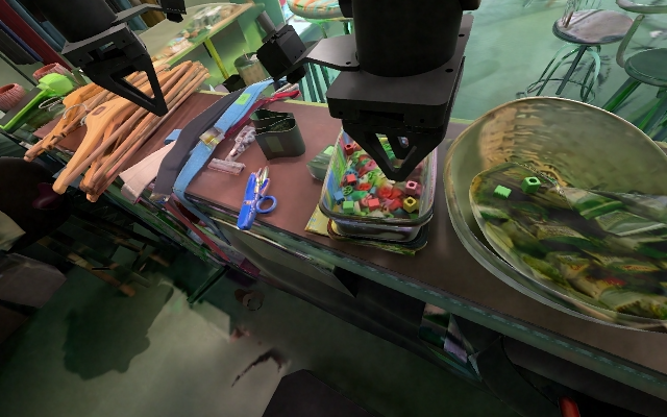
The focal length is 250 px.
Which of the surface at (374, 55) and the lime green card terminal at (41, 92) is at the front, depth-wise?
The closer one is the surface at (374, 55).
how far away is the blue fabric belt at (249, 98) from the lime green card terminal at (41, 92)
Report lengths in m.
Just about 0.757 meters.
How far away from the viewer does the cream fabric belt at (130, 191) sit? Report lengths in m.
It's about 0.477 meters away.
Tell me which of the surface at (278, 94) and the surface at (374, 168) sits nearer to the lens.
The surface at (374, 168) is nearer the lens.
which is nearer, the wooden hanger at (106, 114) or the surface at (553, 123)
the surface at (553, 123)
